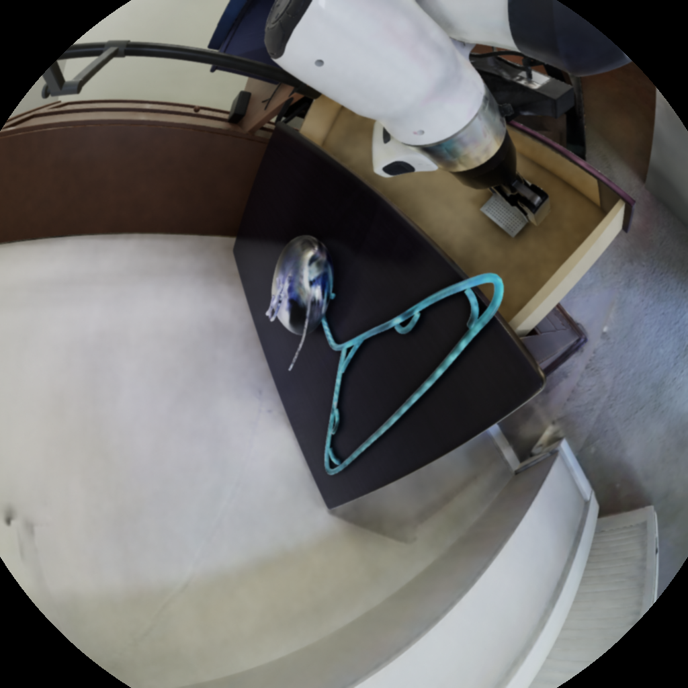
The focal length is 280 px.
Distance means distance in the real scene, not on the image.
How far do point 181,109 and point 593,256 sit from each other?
1.42 metres

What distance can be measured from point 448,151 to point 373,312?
0.23m

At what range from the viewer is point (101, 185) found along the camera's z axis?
1.764 feet

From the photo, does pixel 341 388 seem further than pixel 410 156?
Yes

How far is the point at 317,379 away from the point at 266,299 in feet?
0.91

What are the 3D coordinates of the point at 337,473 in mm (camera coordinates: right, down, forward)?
(-11, 229, 457)

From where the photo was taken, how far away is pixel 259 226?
26.73 inches

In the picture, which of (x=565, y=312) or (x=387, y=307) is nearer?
(x=387, y=307)

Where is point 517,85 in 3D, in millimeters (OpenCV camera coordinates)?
(139, -207, 122)

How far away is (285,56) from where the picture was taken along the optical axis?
0.275 feet

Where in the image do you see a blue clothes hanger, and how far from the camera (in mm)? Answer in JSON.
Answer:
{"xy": [471, 333], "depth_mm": 245}

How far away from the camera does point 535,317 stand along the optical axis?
269mm

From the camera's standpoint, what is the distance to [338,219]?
0.41 metres

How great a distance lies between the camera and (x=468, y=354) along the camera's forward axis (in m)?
0.26

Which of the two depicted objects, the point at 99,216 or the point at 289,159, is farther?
the point at 99,216

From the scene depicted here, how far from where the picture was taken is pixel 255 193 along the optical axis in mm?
709

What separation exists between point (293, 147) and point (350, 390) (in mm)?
543

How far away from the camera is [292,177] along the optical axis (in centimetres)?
52.6
